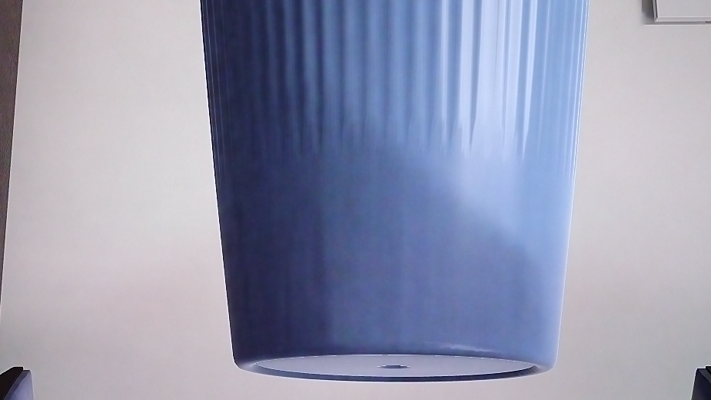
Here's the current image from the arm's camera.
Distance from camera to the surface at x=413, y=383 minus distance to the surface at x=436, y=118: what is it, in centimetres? Approx. 52.0 centimetres.
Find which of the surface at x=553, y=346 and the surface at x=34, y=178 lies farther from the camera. The surface at x=34, y=178.
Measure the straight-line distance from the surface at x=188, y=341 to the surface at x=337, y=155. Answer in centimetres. Approx. 54.8 centimetres.
